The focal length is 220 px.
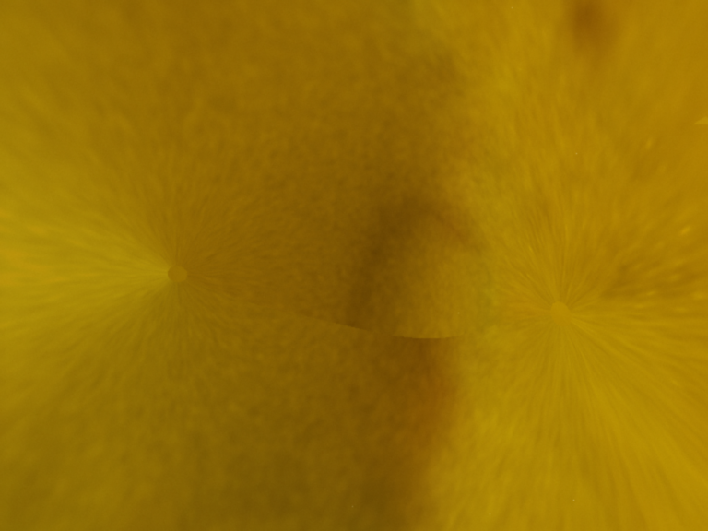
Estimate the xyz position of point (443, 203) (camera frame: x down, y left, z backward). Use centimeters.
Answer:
(-3.6, -5.2, -12.6)

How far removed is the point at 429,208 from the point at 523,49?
8.7 centimetres

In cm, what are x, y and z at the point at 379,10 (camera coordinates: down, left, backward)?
(-9.2, -0.9, -8.0)

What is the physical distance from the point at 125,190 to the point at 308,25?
86 mm

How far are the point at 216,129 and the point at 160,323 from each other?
7.2cm

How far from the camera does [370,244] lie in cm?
15.8

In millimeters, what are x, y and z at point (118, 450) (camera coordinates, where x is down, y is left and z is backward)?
(51, 65, -61)

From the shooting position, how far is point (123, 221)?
65 millimetres

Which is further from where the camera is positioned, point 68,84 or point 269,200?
point 269,200

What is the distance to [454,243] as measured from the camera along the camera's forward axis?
121mm

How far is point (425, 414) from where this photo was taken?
4.06 inches

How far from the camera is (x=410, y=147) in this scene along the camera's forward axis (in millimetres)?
126

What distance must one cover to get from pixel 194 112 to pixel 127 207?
0.038 meters

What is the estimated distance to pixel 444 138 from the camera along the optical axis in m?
0.111

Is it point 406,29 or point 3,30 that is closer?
point 3,30

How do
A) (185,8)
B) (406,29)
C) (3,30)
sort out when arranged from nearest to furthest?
(3,30), (185,8), (406,29)

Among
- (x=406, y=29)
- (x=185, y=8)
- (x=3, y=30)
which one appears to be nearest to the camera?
(x=3, y=30)

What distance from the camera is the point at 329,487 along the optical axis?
0.090 metres

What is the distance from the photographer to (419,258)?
0.502 feet

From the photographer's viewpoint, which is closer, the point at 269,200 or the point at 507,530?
the point at 507,530

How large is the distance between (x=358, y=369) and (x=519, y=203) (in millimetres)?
121

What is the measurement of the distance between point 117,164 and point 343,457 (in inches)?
5.42

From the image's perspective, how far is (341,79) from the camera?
0.100 m
